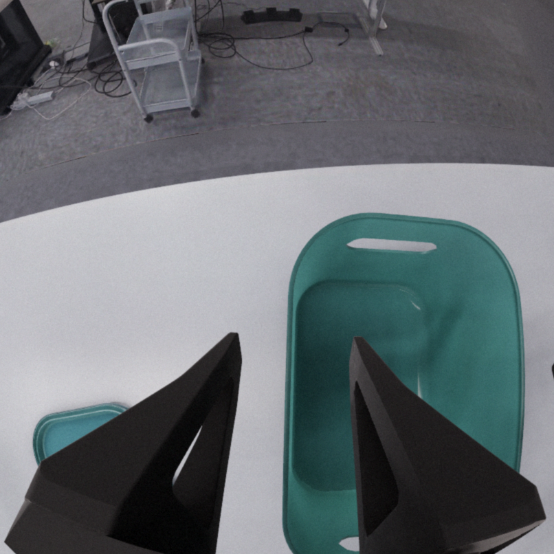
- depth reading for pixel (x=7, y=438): 29 cm.
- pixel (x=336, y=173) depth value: 38 cm.
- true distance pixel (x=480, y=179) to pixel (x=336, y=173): 21 cm.
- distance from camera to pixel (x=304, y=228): 36 cm.
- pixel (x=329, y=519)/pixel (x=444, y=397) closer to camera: Pixel (x=329, y=519).
